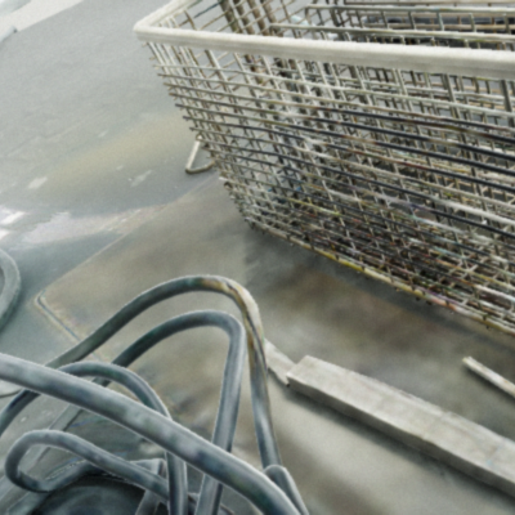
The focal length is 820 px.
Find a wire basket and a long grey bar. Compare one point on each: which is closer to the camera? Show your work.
Wire basket: pixel (497, 68), depth: about 25.9 cm
Long grey bar: pixel (470, 457), depth: about 31.8 cm
Compare the depths: 25.9 < 31.8
Closer: wire basket
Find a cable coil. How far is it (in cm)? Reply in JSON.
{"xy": [57, 381], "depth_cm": 24.7}
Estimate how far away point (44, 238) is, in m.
0.67
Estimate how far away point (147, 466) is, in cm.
34.6
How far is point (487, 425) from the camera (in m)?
0.34
